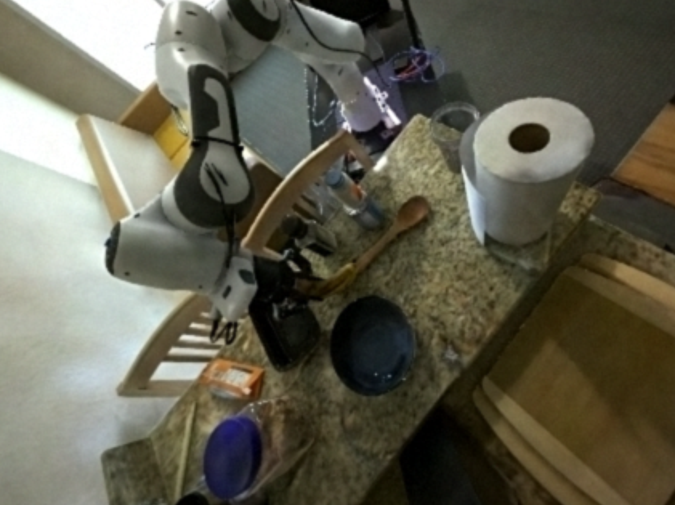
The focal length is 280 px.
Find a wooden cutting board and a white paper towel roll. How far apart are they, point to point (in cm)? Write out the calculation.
Wooden cutting board: at (600, 411), depth: about 51.1 cm
White paper towel roll: at (513, 202), depth: about 41.4 cm
Gap across the image: about 43.2 cm
Depth gap = 51.1 - 41.4 = 9.7 cm
Distance = sqrt(gap across the image^2 + depth gap^2) = sqrt(43.2^2 + 9.7^2) = 44.3 cm
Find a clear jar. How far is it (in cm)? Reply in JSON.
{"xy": [278, 451], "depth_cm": 50.0}
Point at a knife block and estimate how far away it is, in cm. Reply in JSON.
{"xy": [438, 468], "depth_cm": 49.6}
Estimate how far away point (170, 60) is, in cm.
43.1
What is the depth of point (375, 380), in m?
0.582
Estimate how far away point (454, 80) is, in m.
2.025
